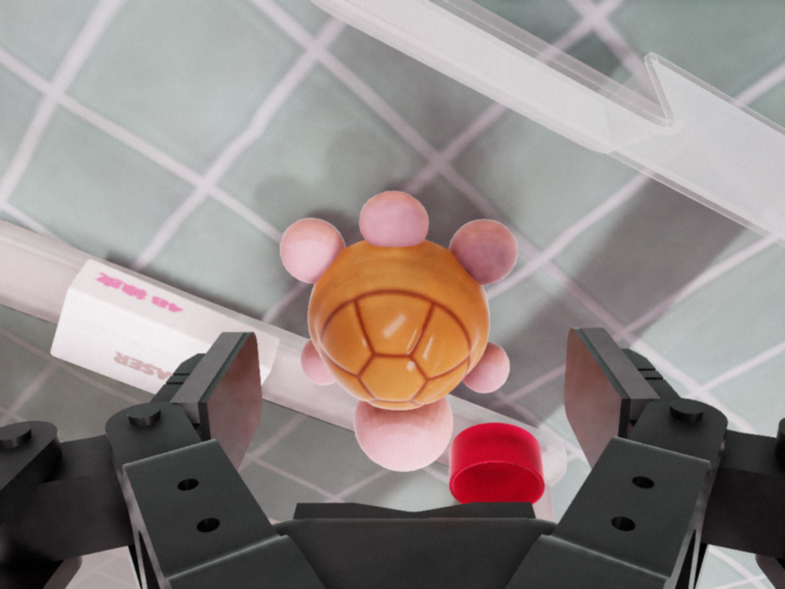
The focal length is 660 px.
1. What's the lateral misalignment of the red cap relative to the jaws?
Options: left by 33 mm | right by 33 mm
right by 33 mm
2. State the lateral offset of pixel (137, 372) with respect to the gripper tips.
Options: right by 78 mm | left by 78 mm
left by 78 mm
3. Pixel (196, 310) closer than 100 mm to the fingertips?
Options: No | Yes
Yes
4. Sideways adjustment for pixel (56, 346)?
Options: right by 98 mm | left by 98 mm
left by 98 mm
